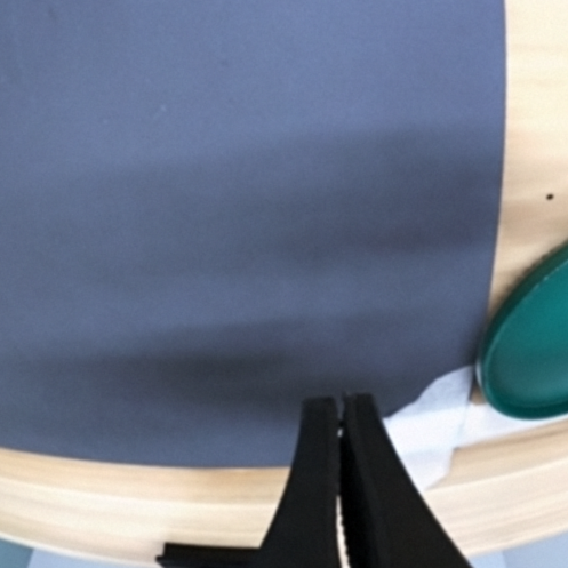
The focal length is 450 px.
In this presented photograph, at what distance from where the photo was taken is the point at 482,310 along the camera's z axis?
13.0cm

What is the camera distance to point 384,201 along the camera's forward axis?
109 mm

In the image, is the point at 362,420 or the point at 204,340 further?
the point at 204,340

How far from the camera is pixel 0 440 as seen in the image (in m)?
0.200

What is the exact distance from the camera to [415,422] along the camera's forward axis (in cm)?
16.6

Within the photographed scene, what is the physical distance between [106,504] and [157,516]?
31 mm

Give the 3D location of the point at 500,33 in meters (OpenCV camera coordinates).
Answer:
(0.049, -0.054, 0.081)

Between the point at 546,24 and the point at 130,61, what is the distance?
97mm

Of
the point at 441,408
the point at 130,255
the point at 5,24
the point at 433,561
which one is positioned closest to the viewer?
the point at 433,561

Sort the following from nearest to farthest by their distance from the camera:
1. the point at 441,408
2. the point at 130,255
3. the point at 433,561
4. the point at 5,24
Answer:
the point at 433,561 < the point at 5,24 < the point at 130,255 < the point at 441,408

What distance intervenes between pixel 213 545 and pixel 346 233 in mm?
249

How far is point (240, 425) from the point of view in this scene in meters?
0.169

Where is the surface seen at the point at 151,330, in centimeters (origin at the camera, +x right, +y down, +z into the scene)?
(-4.2, 1.6, 13.9)

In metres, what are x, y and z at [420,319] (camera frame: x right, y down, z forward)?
(0.041, 0.011, 0.132)

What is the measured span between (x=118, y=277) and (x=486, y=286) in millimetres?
108

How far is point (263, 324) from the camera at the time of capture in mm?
135

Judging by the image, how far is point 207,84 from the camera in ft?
0.301

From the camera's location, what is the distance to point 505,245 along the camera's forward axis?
0.382 ft

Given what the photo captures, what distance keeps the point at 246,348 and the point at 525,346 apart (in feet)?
0.303

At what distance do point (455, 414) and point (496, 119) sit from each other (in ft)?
0.378

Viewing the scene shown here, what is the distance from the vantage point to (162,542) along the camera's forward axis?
0.269 meters

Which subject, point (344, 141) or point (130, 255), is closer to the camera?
point (344, 141)
